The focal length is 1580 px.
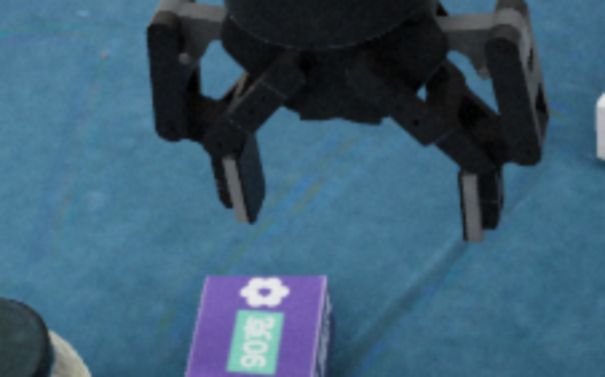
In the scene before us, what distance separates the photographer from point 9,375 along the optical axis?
2.135ft

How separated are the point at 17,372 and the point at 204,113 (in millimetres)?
138

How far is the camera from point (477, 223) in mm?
605

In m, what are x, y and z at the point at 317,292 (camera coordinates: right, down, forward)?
(0.007, 0.048, 0.738)

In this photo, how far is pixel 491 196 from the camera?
0.599 m

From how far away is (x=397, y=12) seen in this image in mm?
528

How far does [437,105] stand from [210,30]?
0.088 m

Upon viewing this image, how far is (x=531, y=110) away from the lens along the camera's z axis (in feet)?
1.832

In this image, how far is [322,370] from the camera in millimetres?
725

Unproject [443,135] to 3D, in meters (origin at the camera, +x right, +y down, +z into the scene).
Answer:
(0.050, -0.019, 0.570)

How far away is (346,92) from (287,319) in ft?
0.597

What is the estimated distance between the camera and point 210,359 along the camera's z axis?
2.348 feet

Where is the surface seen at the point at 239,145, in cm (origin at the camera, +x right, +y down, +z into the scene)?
(-2.5, -1.7, 61.7)

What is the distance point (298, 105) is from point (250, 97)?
0.019 meters

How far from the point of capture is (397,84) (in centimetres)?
56.0

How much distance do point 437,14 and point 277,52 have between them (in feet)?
0.194

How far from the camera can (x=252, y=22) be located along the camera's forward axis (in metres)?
0.532
